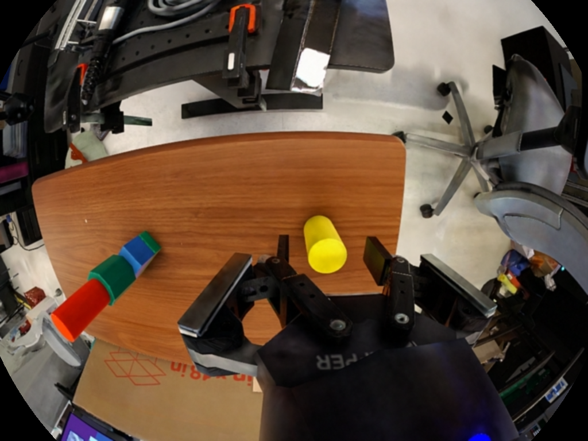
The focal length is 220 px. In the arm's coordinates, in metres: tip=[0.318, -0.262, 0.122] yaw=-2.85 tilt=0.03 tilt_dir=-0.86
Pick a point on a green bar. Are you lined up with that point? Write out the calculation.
Green bar: pixel (152, 243)
Spot straight below the gripper: (319, 223)
Offset right in the picture ≈ -0.185 m
Offset up in the picture ≈ -0.030 m
Picture right, in the arm's axes = (cos(yaw), sin(yaw)) = (cos(-2.85), sin(-2.85)) = (-0.958, -0.287)
Picture up, in the arm's axes = (-sin(yaw), cos(yaw)) = (0.287, -0.958)
Move = offset right * picture right + offset up * picture up = -0.185 * (-0.958, -0.287) + (-0.030) * (0.287, -0.958) = (0.169, 0.082) m
Goal = tip + move = (0.318, -0.262) + (0.169, 0.082) = (0.487, -0.180) m
Distance to move = sqrt(0.169^2 + 0.082^2) = 0.188 m
Lined up (within 0.02 m)? 0.188 >= 0.02, so no
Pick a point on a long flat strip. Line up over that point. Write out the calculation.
Long flat strip: pixel (306, 55)
Spot straight below the gripper: (319, 223)
Offset right in the picture ≈ -0.020 m
Offset up in the picture ≈ 0.175 m
Picture right, in the arm's axes = (cos(yaw), sin(yaw)) = (cos(-2.85), sin(-2.85)) = (-0.958, -0.287)
Picture up, in the arm's axes = (-sin(yaw), cos(yaw)) = (0.287, -0.958)
Move = offset right * picture right + offset up * picture up = -0.020 * (-0.958, -0.287) + 0.175 * (0.287, -0.958) = (0.069, -0.162) m
Goal = tip + move = (0.318, -0.262) + (0.069, -0.162) = (0.387, -0.424) m
Distance to move = sqrt(0.069^2 + (-0.162)^2) = 0.176 m
Lined up already (within 0.02 m)? 0.176 >= 0.02, so no
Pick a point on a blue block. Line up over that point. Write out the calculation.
Blue block: pixel (138, 247)
Spot straight below the gripper: (319, 223)
Offset right in the picture ≈ -0.192 m
Offset up in the picture ≈ -0.026 m
Picture right, in the arm's axes = (cos(yaw), sin(yaw)) = (cos(-2.85), sin(-2.85)) = (-0.958, -0.287)
Picture up, in the arm's axes = (-sin(yaw), cos(yaw)) = (0.287, -0.958)
Move = offset right * picture right + offset up * picture up = -0.192 * (-0.958, -0.287) + (-0.026) * (0.287, -0.958) = (0.176, 0.080) m
Goal = tip + move = (0.318, -0.262) + (0.176, 0.080) = (0.494, -0.182) m
Distance to move = sqrt(0.176^2 + 0.080^2) = 0.193 m
Lined up already (within 0.02 m)? 0.193 >= 0.02, so no
